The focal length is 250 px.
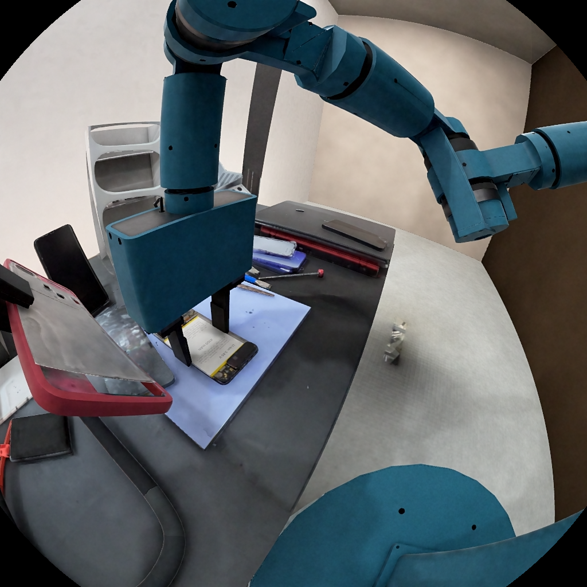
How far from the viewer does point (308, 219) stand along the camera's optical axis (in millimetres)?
596

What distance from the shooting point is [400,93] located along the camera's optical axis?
0.140 meters

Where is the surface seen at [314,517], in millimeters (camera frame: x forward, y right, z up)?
(296, 36, -374)

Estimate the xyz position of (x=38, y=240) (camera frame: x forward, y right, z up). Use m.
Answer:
(0.227, -0.382, 0.079)

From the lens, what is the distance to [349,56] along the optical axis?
0.108 m

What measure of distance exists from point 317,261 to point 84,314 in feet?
1.463

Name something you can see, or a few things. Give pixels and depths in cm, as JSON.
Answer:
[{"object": "dark red slab", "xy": [301, 246], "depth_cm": 53.5}, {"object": "white battery", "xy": [216, 346], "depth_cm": 28.1}]

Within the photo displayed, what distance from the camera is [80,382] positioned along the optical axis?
6.1cm

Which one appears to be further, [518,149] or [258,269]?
[258,269]

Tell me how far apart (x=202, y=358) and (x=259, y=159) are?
0.760 metres

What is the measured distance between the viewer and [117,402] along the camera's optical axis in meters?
0.069

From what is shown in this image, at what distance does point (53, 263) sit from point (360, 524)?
64.3 cm

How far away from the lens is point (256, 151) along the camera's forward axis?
0.777 m

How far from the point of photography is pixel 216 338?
292 mm

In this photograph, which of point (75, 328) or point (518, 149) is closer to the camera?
point (75, 328)

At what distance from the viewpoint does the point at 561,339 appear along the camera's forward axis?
78.9 centimetres

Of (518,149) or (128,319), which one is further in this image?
(128,319)

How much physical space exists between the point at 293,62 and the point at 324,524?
56.4 centimetres
